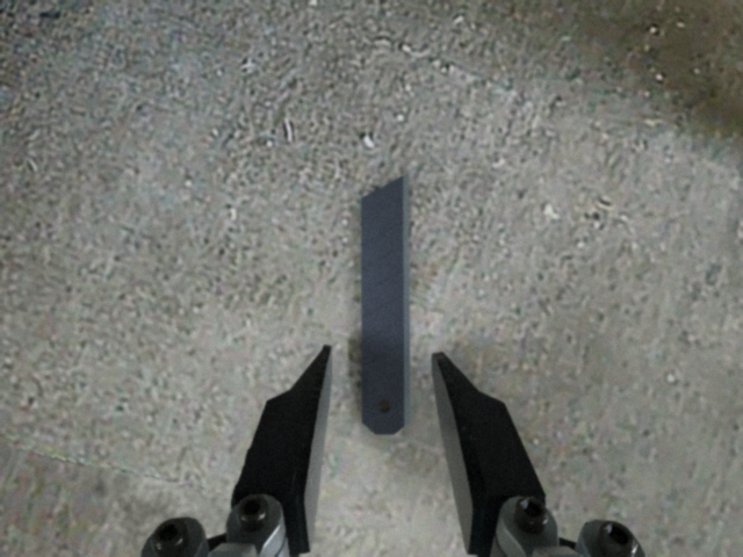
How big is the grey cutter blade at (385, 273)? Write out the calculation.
True size: about 9.3 cm
Opposite edges: (385, 184), (385, 435)
Size in pixels = 435 - 184 = 251 px
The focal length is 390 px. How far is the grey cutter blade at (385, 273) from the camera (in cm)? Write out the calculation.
Distance = focal length * true size / size in pixels = 390 * 9.3 / 251 = 14.5 cm
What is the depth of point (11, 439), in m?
0.148
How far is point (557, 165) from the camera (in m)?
0.150
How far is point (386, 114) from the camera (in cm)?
15.1
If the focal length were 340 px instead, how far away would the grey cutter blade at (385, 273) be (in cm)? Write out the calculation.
Distance = focal length * true size / size in pixels = 340 * 9.3 / 251 = 12.6 cm
